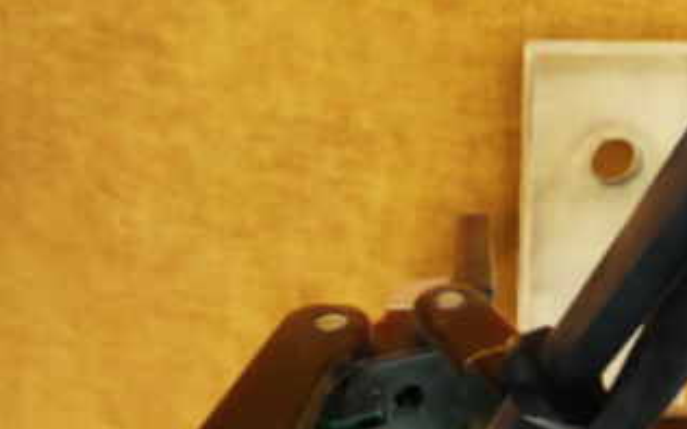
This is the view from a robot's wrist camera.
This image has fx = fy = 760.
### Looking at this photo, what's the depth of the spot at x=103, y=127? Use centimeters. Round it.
Approx. 18 cm

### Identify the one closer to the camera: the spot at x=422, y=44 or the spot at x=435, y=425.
The spot at x=435, y=425

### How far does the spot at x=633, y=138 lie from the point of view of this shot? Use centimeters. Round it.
Approx. 15 cm

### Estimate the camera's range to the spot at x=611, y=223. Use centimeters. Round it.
Approx. 16 cm

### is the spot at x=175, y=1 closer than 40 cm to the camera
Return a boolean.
True

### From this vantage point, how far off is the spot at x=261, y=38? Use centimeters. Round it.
Approx. 16 cm

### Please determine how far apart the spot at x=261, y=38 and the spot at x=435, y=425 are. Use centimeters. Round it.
Approx. 9 cm

